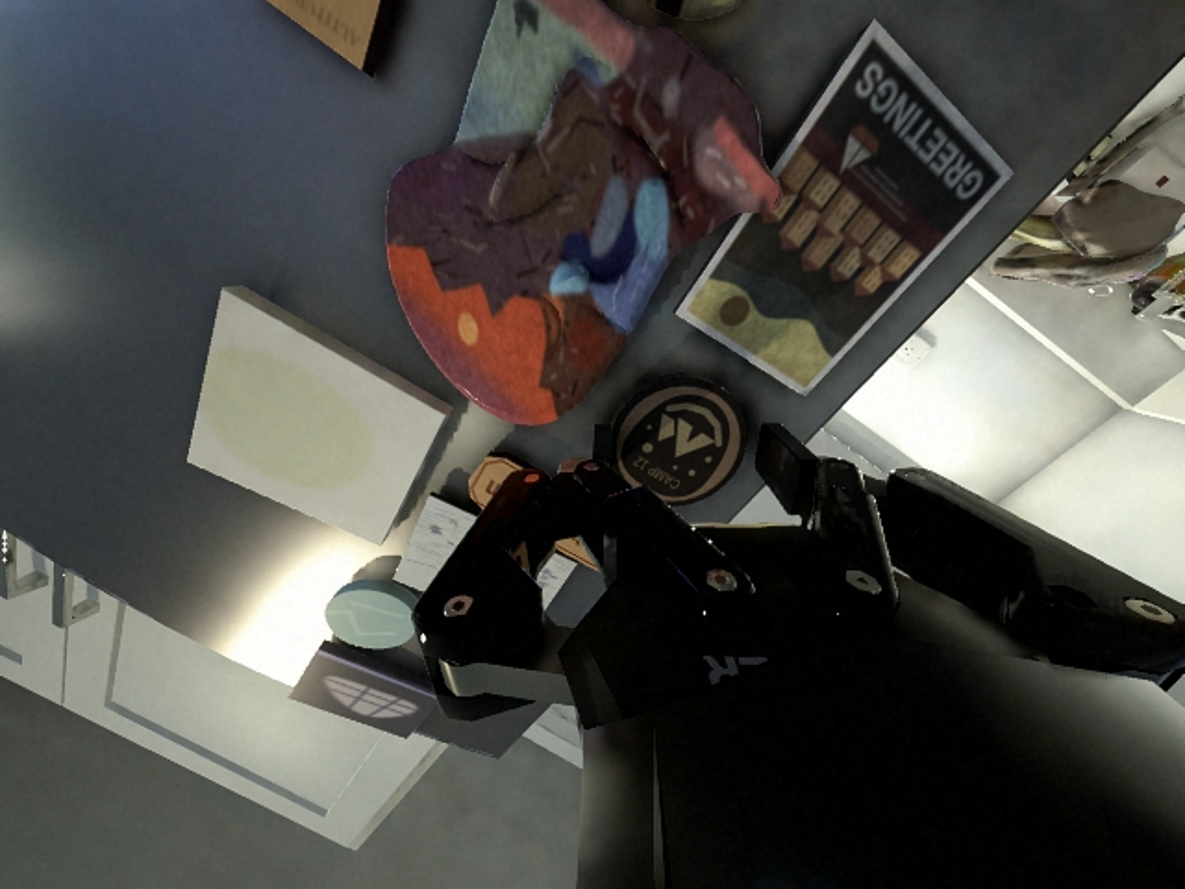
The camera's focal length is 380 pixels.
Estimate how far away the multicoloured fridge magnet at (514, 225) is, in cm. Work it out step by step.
True size ~ 12.4 cm
Endpoints: (411, 327), (696, 46)
Apparent size = sqrt((696 - 411)**2 + (327 - 46)**2) = 400 px
Depth = focal length * true size / apparent size = 380 * 12.4 / 400 = 11.8 cm
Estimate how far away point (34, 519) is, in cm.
23.9
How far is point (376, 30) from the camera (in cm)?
11.8
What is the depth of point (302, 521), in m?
0.21
